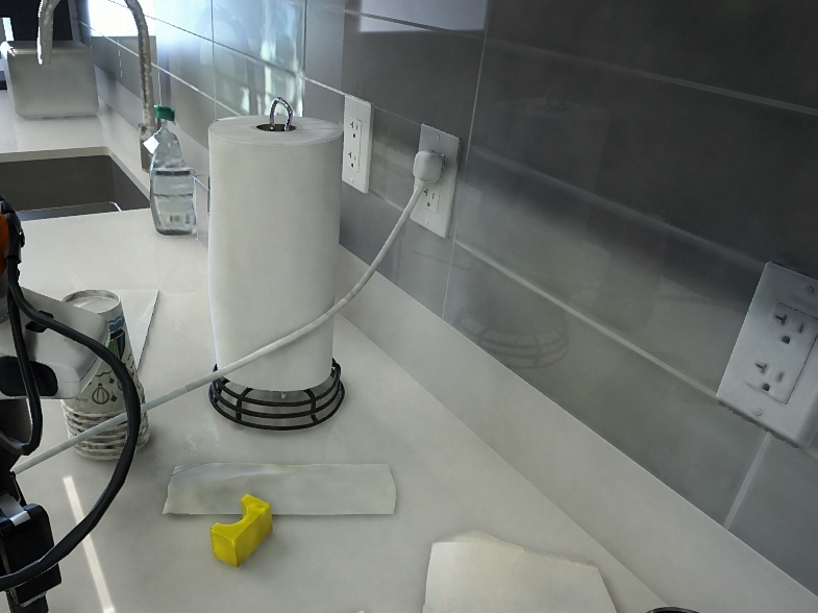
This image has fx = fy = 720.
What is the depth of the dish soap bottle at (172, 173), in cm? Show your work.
Actual span ≈ 22.5 cm
Edges: (172, 108), (172, 235)
Span in pixels = 235 − 108 = 127 px
Depth = focal length × actual span ÷ span in pixels = 720 × 22.5 ÷ 127 = 127.6 cm
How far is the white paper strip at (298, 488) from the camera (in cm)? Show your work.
Actual span ≈ 23.6 cm
Edges: (168, 488), (395, 488)
Span in pixels = 395 − 168 = 227 px
Depth = focal length × actual span ÷ span in pixels = 720 × 23.6 ÷ 227 = 74.9 cm
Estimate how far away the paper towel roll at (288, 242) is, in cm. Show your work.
Actual span ≈ 14.1 cm
Edges: (208, 242), (338, 242)
Span in pixels = 338 − 208 = 130 px
Depth = focal length × actual span ÷ span in pixels = 720 × 14.1 ÷ 130 = 78.1 cm
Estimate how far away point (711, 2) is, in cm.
50.1
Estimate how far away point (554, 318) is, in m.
0.70
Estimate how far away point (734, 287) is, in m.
0.53
